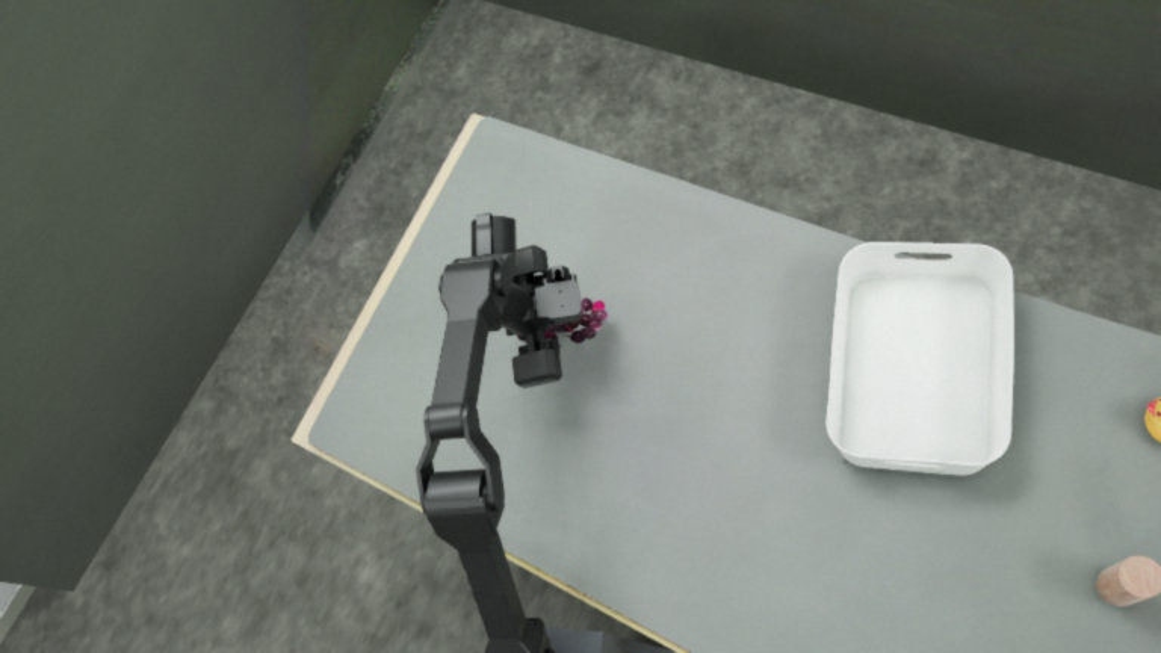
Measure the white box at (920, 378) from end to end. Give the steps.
Real size ≈ 29.4 cm
Edges: (916, 471), (927, 243)
Size in pixels = sqrt((927 - 916)^2 + (471 - 243)^2) = 228 px
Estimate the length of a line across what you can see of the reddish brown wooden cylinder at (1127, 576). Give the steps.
Real size ≈ 4.9 cm
Edges: (1123, 561), (1136, 602)
Size in pixels = sqrt((1136 - 1123)^2 + (602 - 561)^2) = 43 px
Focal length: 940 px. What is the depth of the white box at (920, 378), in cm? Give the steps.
Distance from the camera = focal length * real size / size in pixels = 940 * 29.4 / 228 = 121.2 cm
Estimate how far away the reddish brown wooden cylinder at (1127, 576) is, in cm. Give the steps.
Distance from the camera = focal length * real size / size in pixels = 940 * 4.9 / 43 = 107.1 cm
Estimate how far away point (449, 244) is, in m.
1.510
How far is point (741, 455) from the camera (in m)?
1.269
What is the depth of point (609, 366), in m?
1.364
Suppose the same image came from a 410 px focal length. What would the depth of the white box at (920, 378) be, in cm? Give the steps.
Distance from the camera = focal length * real size / size in pixels = 410 * 29.4 / 228 = 52.9 cm
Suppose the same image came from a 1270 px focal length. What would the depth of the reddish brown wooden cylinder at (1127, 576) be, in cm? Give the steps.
Distance from the camera = focal length * real size / size in pixels = 1270 * 4.9 / 43 = 144.7 cm
